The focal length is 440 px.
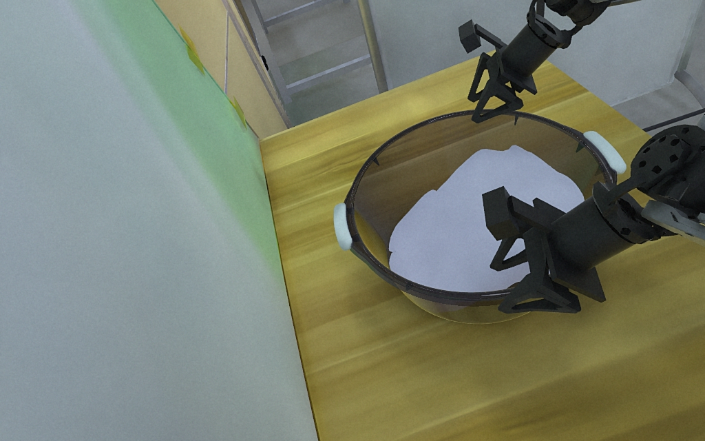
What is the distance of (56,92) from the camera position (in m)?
0.426

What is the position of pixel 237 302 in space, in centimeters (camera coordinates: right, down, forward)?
(-15.1, 10.8, 57.7)

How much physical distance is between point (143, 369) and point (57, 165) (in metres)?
0.188

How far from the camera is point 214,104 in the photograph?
3.020 feet

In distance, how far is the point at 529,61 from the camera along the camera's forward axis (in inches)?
25.30

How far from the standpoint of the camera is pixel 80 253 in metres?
0.348

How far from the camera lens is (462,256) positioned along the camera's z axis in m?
0.650

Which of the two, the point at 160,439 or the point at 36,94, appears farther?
the point at 36,94

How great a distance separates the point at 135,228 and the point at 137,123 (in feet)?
0.605

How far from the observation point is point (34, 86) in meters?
0.398

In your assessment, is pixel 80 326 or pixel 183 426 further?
pixel 183 426

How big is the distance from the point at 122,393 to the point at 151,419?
1.26 inches

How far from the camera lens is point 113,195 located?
0.431 meters

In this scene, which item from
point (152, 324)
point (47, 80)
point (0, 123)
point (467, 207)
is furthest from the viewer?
point (467, 207)

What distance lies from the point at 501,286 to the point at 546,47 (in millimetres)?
346

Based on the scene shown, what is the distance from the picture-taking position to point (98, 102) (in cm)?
49.2

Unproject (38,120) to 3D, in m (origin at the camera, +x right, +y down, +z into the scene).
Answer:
(-0.273, -0.087, 0.379)

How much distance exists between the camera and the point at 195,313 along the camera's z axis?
1.526 ft

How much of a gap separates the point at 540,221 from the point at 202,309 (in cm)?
36.4

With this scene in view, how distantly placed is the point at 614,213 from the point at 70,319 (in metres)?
0.435

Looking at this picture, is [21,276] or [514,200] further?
[514,200]

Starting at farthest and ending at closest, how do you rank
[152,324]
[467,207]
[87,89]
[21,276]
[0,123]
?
[467,207]
[87,89]
[152,324]
[0,123]
[21,276]

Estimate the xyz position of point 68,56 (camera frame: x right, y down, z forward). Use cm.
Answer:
(-31.1, -18.0, 47.9)
